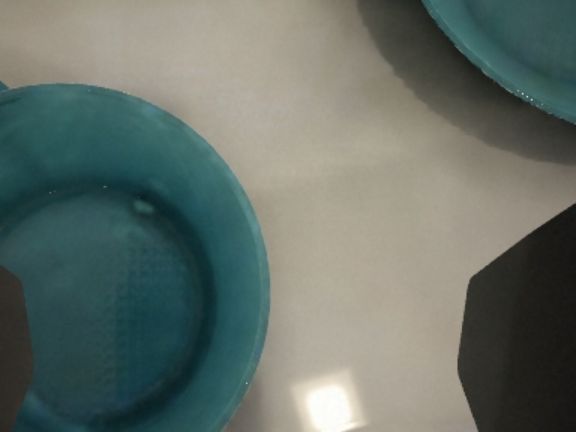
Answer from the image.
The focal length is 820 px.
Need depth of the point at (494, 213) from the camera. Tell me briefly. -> Roughly 25.8 cm.
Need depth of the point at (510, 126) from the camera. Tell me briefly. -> Roughly 26.4 cm.
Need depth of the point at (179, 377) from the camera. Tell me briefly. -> Roughly 23.7 cm.
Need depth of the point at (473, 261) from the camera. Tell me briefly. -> Roughly 25.4 cm.
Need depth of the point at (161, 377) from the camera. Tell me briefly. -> Roughly 23.7 cm.
